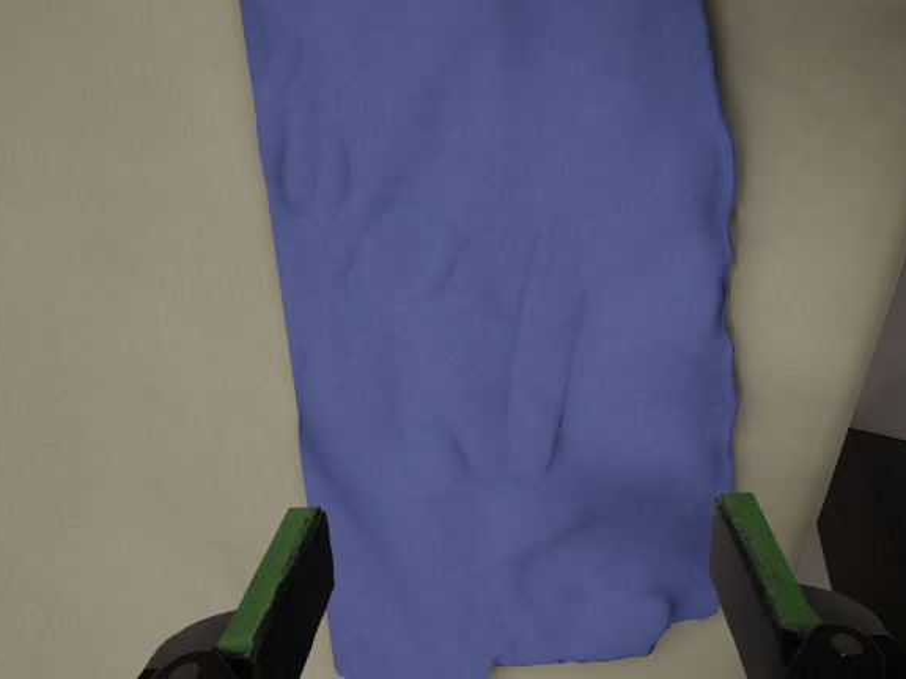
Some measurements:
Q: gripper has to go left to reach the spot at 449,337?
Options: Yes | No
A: Yes
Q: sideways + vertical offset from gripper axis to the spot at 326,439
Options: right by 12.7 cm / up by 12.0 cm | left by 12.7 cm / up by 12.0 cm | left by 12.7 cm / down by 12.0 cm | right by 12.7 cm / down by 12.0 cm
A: left by 12.7 cm / down by 12.0 cm
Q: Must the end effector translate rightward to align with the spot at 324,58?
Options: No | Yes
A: No
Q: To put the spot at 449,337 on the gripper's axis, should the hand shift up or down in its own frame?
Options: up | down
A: down
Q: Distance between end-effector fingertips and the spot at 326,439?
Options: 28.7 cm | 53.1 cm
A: 28.7 cm
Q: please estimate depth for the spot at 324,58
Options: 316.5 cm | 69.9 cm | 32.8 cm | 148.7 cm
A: 32.8 cm
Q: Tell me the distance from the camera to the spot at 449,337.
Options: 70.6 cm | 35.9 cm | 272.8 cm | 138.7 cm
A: 35.9 cm
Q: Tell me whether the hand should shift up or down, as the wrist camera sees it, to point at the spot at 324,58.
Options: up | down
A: up
